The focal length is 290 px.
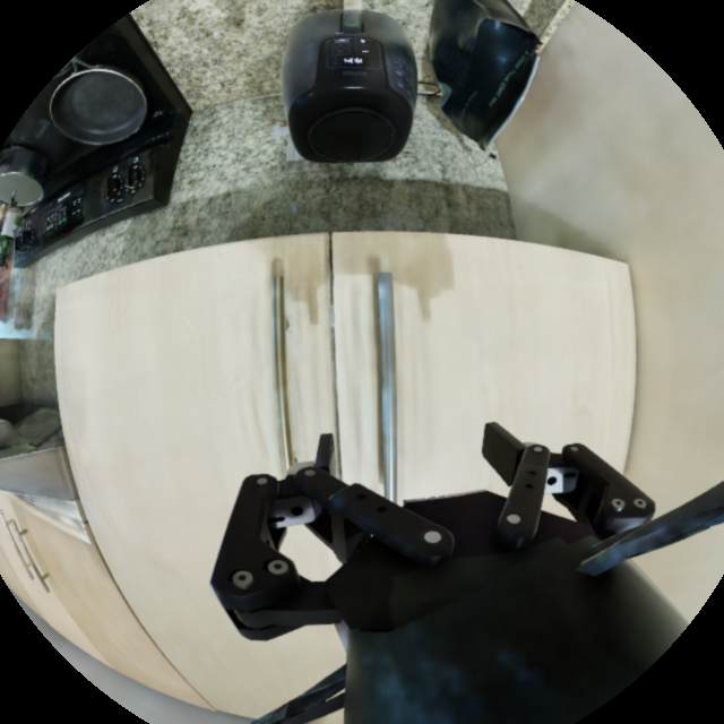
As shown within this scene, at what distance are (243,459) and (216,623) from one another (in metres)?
0.31

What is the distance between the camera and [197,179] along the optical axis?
519mm

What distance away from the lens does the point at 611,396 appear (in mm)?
274

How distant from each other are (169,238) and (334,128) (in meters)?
0.44

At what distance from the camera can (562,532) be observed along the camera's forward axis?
61 mm

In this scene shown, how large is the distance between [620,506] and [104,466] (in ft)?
1.53

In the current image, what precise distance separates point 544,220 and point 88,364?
78.5 centimetres

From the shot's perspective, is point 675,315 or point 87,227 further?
point 87,227

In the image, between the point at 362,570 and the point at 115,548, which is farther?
the point at 115,548

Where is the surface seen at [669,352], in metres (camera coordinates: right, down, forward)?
(0.385, -0.012, 0.215)

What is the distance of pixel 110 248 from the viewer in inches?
20.24

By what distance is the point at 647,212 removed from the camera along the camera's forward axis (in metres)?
0.21

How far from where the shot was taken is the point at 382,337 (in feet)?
0.75

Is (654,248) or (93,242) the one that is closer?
(654,248)

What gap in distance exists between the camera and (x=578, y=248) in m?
0.37

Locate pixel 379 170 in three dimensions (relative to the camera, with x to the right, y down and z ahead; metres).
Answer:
(0.038, -0.421, 0.539)

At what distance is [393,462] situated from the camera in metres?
0.23

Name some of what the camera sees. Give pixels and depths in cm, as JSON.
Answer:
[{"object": "black air fryer", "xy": [322, 94], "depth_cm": 29.0}, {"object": "black frying pan", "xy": [137, 122], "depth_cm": 39.0}]
